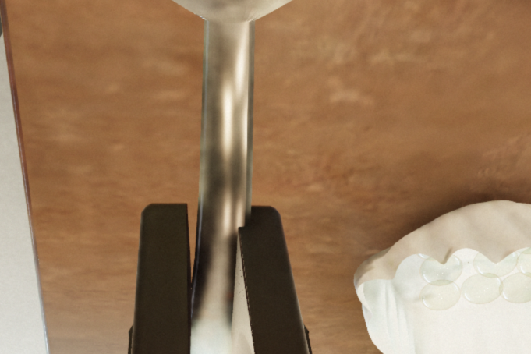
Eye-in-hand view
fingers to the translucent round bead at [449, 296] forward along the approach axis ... 10.0 cm
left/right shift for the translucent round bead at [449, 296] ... right by 11.6 cm
